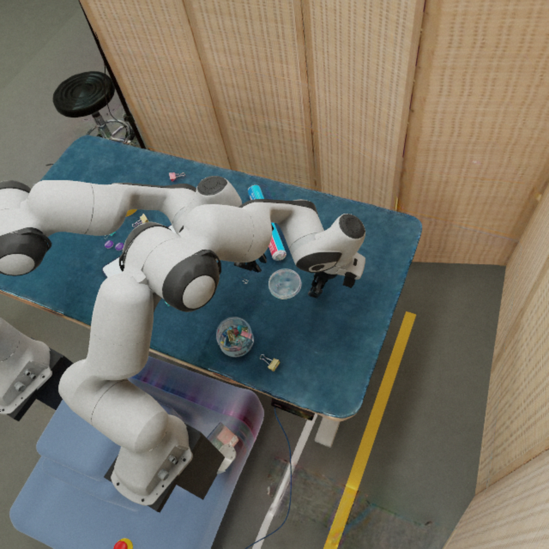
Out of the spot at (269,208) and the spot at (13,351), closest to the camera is the spot at (269,208).
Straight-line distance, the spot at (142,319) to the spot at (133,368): eleven centimetres.
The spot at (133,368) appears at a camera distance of ninety-two centimetres.
